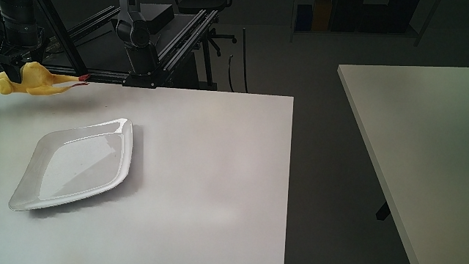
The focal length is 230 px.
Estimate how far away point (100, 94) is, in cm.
75.0
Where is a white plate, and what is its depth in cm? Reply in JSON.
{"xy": [69, 171], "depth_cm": 52.0}
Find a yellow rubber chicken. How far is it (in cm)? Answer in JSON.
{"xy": [34, 81], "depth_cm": 59.3}
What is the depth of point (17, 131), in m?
0.64
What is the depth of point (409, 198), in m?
0.44
